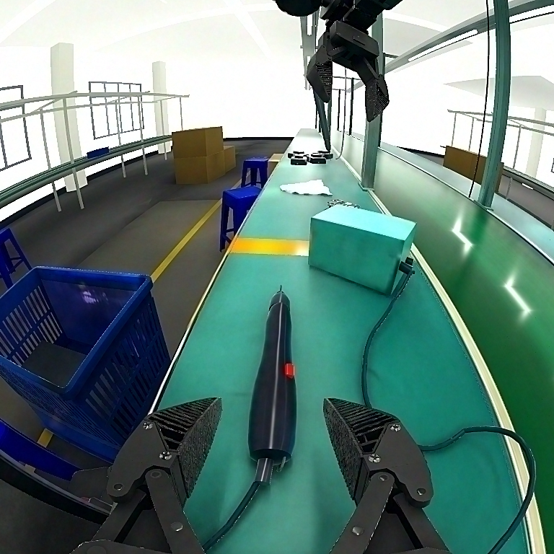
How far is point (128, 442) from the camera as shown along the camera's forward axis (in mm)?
85

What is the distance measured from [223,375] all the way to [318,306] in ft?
0.539

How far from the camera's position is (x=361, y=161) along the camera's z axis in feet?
5.021

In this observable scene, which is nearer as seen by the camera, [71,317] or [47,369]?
[47,369]

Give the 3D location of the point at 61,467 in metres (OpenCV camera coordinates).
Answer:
(-0.602, 0.534, 0.455)

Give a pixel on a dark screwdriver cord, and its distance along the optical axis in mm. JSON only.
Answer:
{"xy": [428, 448], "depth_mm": 188}

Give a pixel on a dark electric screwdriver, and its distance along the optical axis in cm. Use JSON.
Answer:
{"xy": [270, 417], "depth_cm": 19.3}

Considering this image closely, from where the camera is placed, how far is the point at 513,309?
36.0cm

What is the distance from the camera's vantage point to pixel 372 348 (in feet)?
1.007

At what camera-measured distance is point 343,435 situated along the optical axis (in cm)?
10.8

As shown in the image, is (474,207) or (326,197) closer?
(326,197)

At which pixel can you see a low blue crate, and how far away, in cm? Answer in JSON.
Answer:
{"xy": [51, 423], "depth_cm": 68.3}

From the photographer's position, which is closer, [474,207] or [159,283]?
[474,207]

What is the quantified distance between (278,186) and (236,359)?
747 mm

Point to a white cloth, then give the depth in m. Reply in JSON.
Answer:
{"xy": [291, 188], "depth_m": 0.845}

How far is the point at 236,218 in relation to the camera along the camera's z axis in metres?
1.623

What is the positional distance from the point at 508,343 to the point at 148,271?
1.930 metres

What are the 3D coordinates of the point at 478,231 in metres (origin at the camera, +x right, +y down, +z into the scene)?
(0.609, -0.138, 0.659)

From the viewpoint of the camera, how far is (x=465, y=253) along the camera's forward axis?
1.745 feet

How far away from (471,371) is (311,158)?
129.3 centimetres

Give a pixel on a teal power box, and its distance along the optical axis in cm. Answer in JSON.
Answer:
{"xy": [361, 234], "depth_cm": 37.3}

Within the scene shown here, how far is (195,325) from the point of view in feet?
1.117
